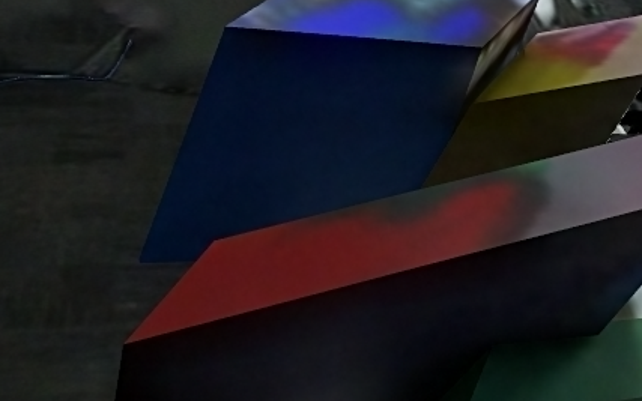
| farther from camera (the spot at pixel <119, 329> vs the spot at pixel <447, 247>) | the spot at pixel <119, 329> |
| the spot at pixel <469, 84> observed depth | 257 mm |
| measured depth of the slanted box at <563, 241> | 185 mm |
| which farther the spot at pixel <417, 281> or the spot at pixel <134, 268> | the spot at pixel <134, 268> |
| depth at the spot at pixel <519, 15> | 266 mm |
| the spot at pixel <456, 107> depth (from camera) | 264 mm |
